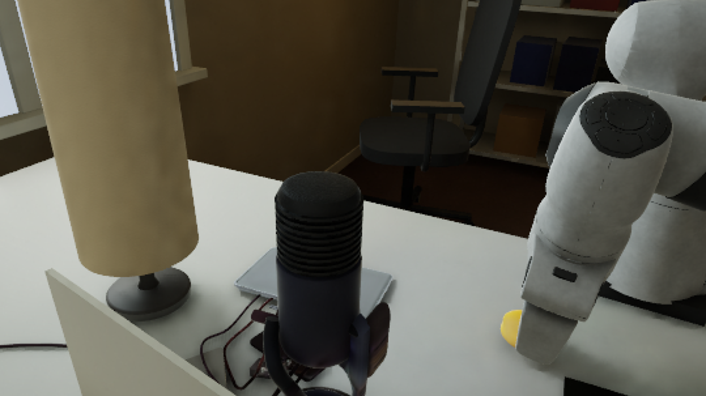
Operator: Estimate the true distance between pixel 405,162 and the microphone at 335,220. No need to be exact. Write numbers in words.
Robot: one hundred sixty-four centimetres
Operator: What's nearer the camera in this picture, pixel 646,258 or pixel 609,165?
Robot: pixel 609,165
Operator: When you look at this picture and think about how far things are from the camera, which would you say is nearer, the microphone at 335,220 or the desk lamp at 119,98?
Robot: the microphone
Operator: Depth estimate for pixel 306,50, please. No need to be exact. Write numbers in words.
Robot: two hundred thirty-five centimetres
